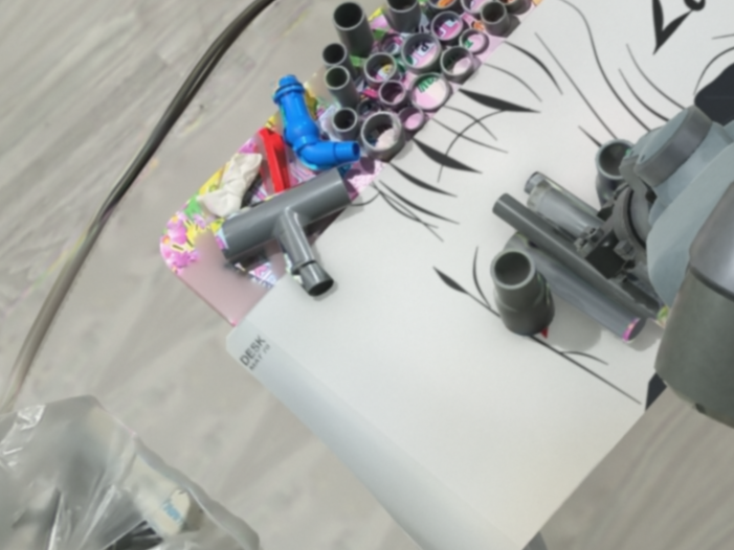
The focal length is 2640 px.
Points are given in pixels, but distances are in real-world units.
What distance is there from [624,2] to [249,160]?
32.8 centimetres

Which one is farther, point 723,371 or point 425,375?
point 425,375

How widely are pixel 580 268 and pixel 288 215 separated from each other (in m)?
0.241

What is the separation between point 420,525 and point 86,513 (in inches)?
14.83

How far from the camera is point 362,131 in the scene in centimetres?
210.8

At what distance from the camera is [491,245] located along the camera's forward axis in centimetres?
206.6

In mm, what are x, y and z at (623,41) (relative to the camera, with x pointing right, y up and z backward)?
(206, 188, -2114)

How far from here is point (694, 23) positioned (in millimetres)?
2108

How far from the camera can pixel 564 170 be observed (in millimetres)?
2079

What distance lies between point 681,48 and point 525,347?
280 mm

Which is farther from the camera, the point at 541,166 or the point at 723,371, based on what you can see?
the point at 541,166

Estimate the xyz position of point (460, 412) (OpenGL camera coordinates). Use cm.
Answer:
(7.1, -10.5, -201.7)

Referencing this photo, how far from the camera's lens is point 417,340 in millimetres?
2047

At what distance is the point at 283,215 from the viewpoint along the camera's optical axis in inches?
81.93

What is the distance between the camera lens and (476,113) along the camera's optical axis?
211.3cm

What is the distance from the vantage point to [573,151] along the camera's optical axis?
208.5 cm

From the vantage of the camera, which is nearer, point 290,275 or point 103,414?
point 290,275
